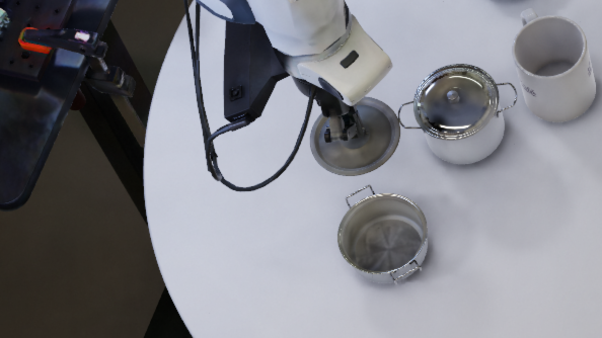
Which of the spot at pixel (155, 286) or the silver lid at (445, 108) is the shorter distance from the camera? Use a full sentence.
Of the spot at pixel (155, 286) and the silver lid at (445, 108), the shallower in depth is the silver lid at (445, 108).
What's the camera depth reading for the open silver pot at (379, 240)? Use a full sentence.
From the viewpoint of this photo, the open silver pot at (379, 240) is 2.90m away.
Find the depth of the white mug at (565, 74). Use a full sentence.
The depth of the white mug at (565, 74) is 2.84m.
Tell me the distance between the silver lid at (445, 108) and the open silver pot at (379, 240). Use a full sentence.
Going straight from the silver lid at (445, 108) to the open silver pot at (379, 240) covers 0.16m.
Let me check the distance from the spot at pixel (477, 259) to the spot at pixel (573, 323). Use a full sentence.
The spot at pixel (477, 259) and the spot at pixel (573, 323) sit about 0.13m from each other.
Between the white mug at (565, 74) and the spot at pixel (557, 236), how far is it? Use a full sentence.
The direct distance between the spot at pixel (557, 236) and the white mug at (565, 74) works out to 0.18m.
